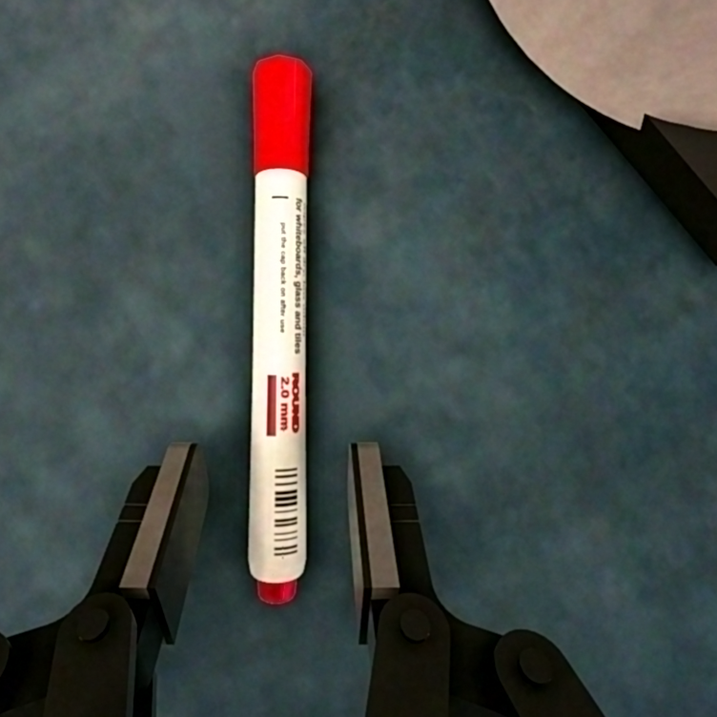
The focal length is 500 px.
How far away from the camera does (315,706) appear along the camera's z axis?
0.489 feet

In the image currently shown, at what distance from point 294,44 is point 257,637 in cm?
17.6

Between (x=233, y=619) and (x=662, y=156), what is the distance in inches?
7.01

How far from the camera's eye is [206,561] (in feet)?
0.48

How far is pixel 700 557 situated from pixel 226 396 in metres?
0.14

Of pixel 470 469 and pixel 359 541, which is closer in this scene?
pixel 359 541

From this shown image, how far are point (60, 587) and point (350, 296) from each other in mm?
117

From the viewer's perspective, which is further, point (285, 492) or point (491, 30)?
point (491, 30)

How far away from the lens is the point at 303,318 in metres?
0.14

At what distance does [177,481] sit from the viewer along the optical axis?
11.1 cm

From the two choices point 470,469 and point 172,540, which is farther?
point 470,469

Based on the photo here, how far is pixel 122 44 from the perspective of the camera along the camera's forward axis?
143 mm

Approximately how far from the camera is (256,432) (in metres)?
0.13

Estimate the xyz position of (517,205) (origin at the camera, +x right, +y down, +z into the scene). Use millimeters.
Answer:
(48, -47, 154)

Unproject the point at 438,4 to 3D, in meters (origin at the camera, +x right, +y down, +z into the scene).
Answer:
(0.025, -0.112, 0.152)

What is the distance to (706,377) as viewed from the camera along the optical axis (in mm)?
159

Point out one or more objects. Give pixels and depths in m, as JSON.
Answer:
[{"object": "red capped marker", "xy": [273, 478], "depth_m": 0.132}]

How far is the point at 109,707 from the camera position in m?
0.08
